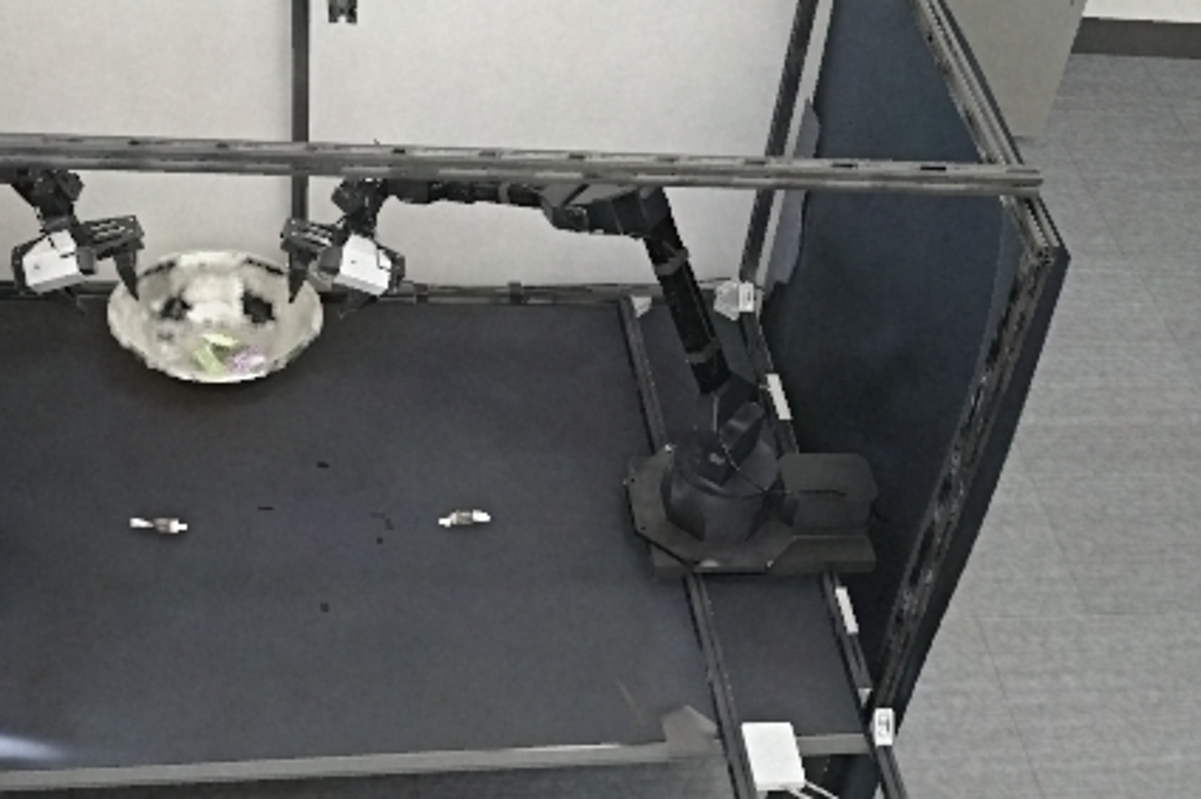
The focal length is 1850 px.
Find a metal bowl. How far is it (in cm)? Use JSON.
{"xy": [225, 293], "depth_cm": 234.9}
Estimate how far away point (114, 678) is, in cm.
194.4
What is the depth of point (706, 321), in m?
2.073
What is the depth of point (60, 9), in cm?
209.5
